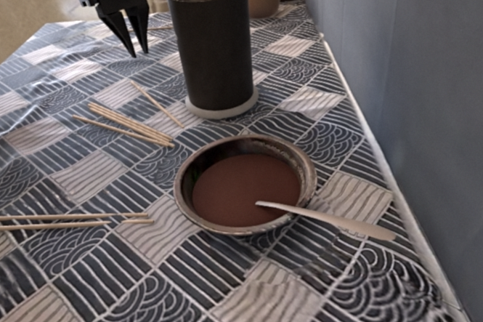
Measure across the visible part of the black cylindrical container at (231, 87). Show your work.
Real span ~ 10.3 cm
Opposite edges: (178, 51), (251, 44)
Apparent span = sqrt((251 - 178)**2 + (51 - 44)**2) = 73 px
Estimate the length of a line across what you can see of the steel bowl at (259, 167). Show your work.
Real span ~ 15.2 cm
Opposite edges: (173, 184), (316, 184)
Apparent span = 316 - 173 = 143 px
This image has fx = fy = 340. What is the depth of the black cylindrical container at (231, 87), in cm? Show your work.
Depth = focal length * real span / apparent span = 340 * 10.3 / 73 = 48.0 cm
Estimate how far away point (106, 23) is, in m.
0.549
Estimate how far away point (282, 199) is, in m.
0.367
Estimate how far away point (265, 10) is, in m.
0.787
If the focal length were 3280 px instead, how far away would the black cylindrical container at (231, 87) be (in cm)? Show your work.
Depth = focal length * real span / apparent span = 3280 * 10.3 / 73 = 462.8 cm
